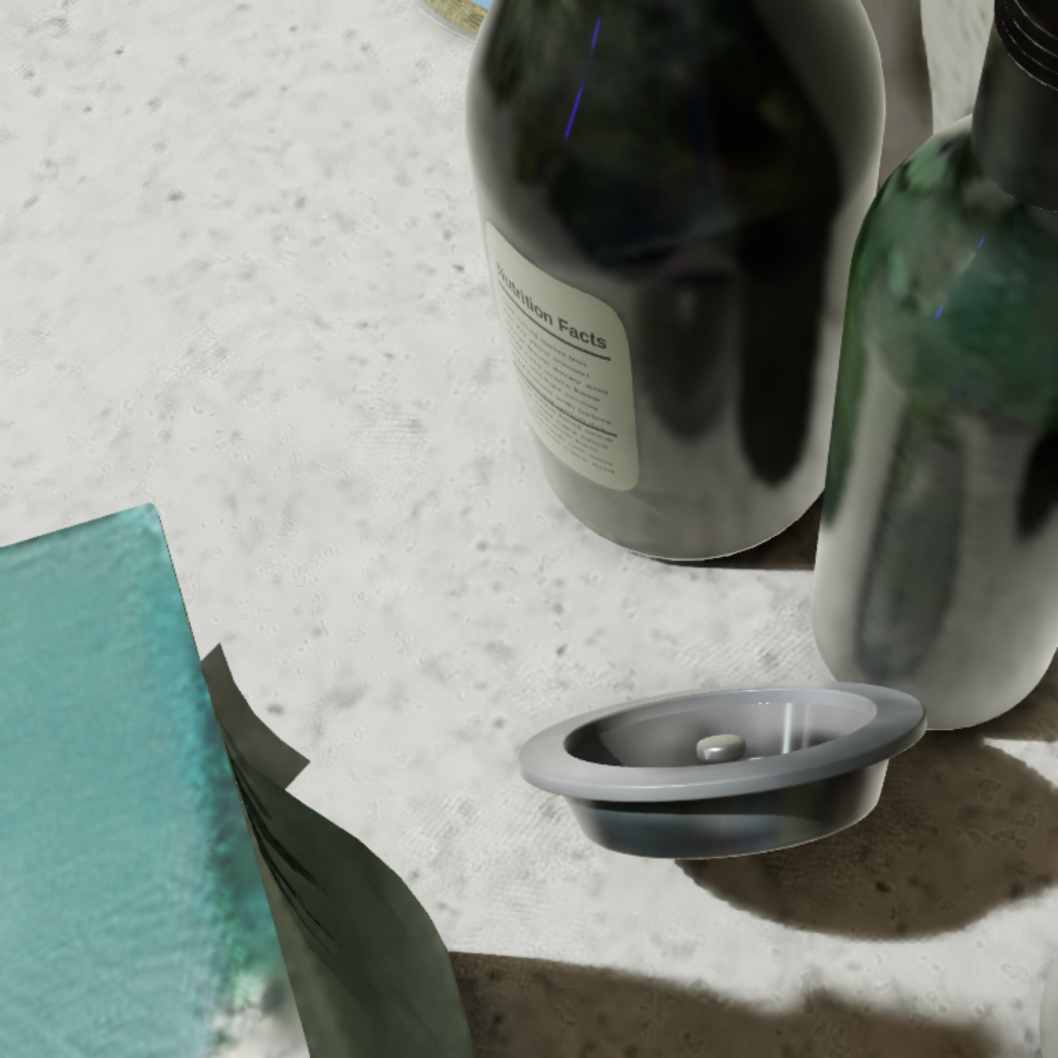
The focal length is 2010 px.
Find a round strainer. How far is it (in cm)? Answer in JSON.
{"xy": [682, 791], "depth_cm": 43.9}
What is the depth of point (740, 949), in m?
0.52
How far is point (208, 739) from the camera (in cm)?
24.3
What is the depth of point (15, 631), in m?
0.25
